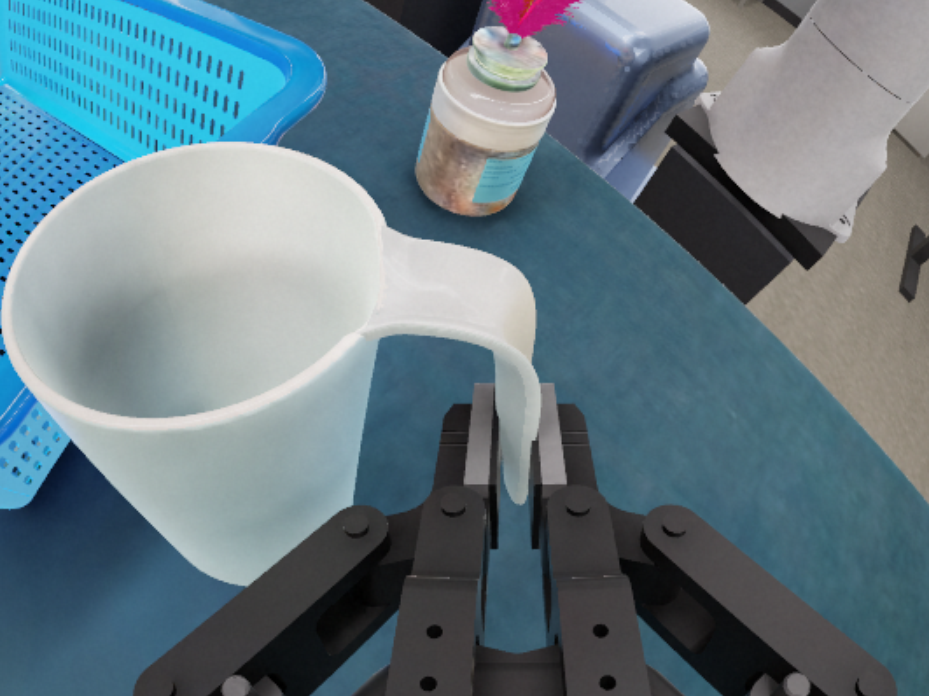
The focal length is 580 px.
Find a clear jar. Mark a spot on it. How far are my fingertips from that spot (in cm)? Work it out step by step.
Where the fingertips would meet: at (514, 428), depth ≈ 14.5 cm
Clear jar: at (443, 163), depth ≈ 31.3 cm
Forward = object depth − fingertip depth = 31.3 − 14.5 = 16.8 cm
Right of the fingertips ≈ -3.8 cm
Down from the fingertips ≈ -12.2 cm
Total distance = √(forward² + right² + down²) = √(16.8² + (-3.8)² + (-12.2)²) = 21.1 cm
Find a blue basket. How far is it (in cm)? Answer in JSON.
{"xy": [263, 114], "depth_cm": 20.1}
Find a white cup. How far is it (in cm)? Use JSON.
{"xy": [242, 270], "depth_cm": 14.6}
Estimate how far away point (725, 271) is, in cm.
48.7
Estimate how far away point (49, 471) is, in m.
0.204
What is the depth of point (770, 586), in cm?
8.9
